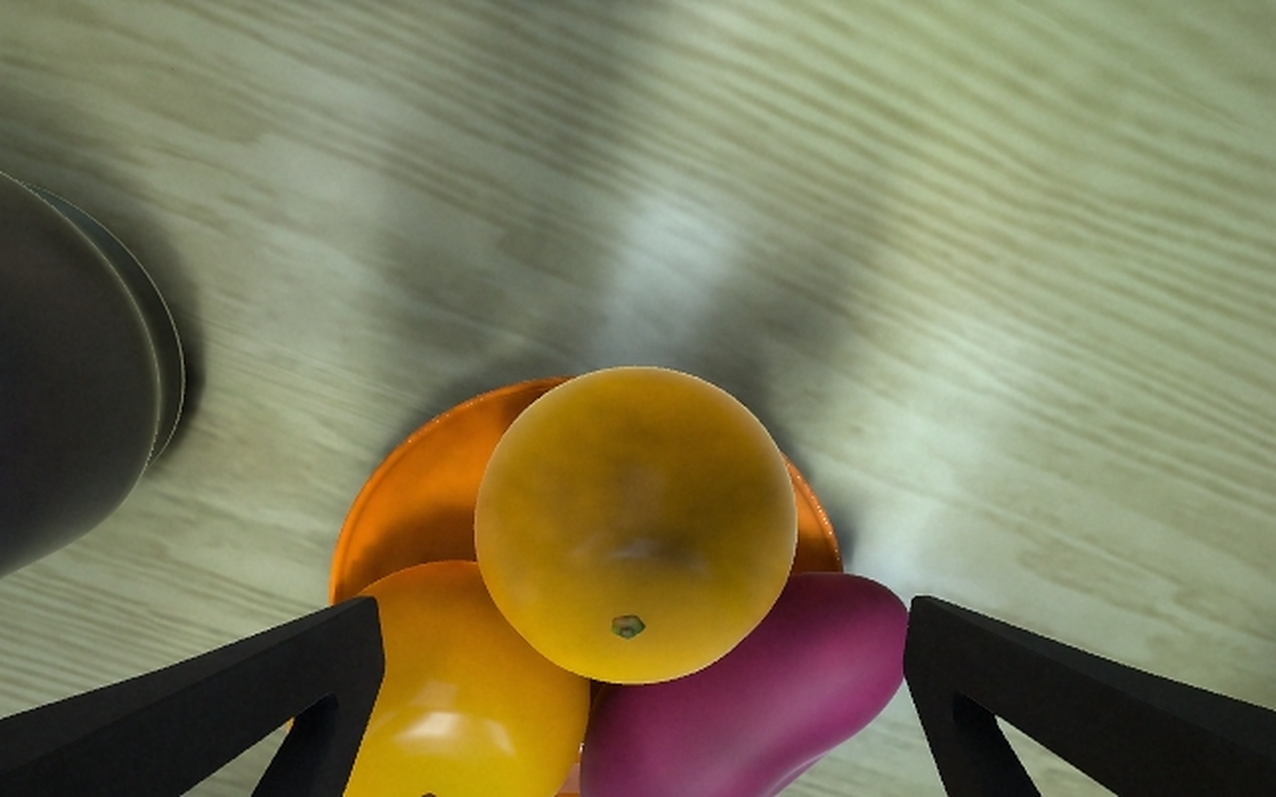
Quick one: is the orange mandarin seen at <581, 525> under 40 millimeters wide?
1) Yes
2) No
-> 2
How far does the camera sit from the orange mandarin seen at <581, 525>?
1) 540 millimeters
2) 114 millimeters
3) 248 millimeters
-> 2
